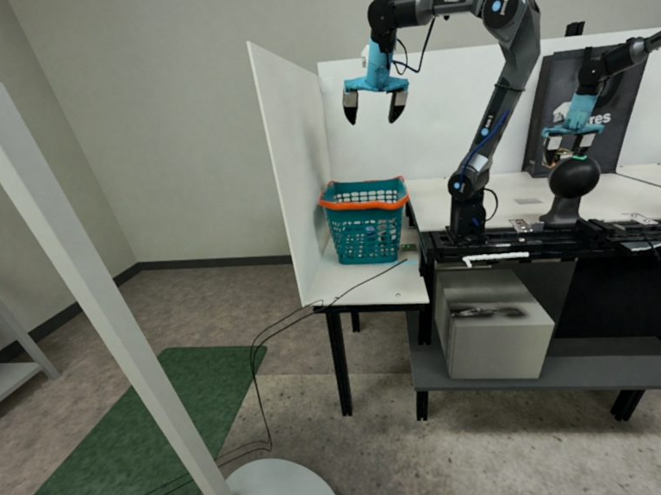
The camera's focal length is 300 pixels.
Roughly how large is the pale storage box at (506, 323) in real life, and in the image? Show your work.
Real size: about 32.9 cm
Opposite edges: (437, 325), (553, 323)
Apparent size = sqrt((553 - 437)^2 + (325 - 323)^2) = 116 px
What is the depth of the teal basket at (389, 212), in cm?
88.8
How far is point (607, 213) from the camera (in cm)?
77.6
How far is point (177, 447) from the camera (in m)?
0.720
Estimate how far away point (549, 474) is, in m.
0.971
